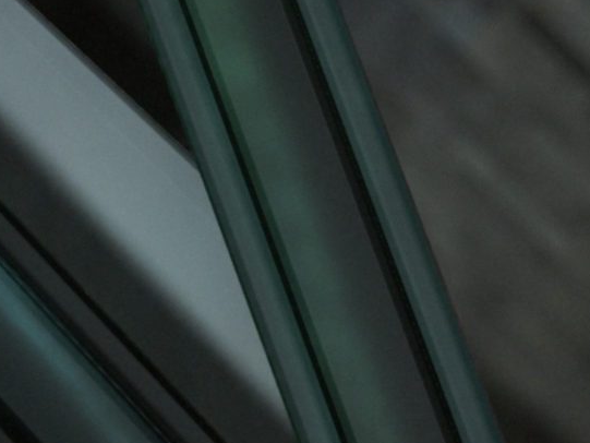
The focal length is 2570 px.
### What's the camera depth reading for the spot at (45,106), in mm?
393 millimeters

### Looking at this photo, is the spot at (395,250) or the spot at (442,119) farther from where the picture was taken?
The spot at (442,119)

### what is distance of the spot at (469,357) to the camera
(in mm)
266 millimeters

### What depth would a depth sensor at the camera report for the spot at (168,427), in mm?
296 millimeters

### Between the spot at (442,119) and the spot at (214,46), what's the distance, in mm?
871 millimeters

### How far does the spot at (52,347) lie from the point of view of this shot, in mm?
302 millimeters

